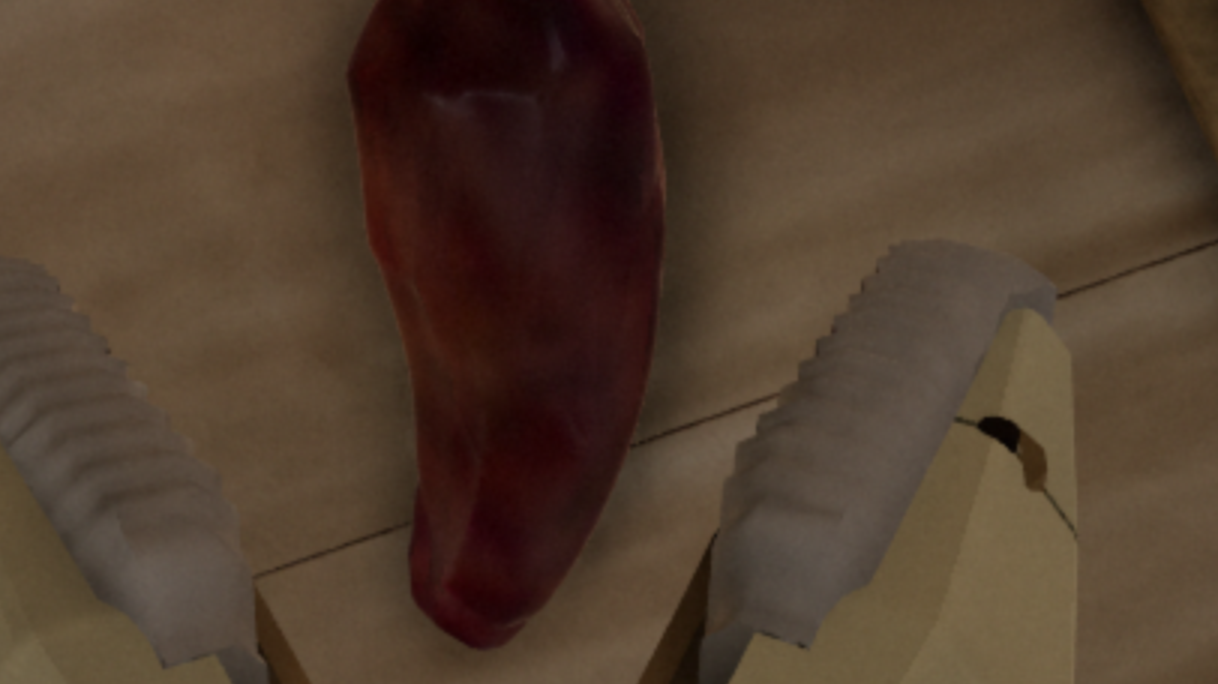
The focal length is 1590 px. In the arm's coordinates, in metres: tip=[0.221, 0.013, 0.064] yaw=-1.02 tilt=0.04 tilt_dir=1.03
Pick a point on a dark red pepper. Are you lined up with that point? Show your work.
Dark red pepper: at (505, 358)
Where the gripper would land: (464, 152)
Gap right in the image ~ 0.007 m
Gap up in the image ~ -0.035 m
Image right, in the arm's axes = (cos(yaw), sin(yaw)) = (cos(-1.02), sin(-1.02)) = (0.523, -0.852)
Image up, in the arm's axes = (-sin(yaw), cos(yaw)) = (0.852, 0.523)
Move = gap right * image right + gap up * image up = 0.007 * (0.523, -0.852) + (-0.035) * (0.852, 0.523) = (-0.026, -0.024) m
Goal = tip + move = (0.221, 0.013) + (-0.026, -0.024) = (0.195, -0.011) m
Length of the move = sqrt((-0.026)**2 + (-0.024)**2) = 0.035 m
Lined up (within 0.02 m)? 0.035 >= 0.02, so no
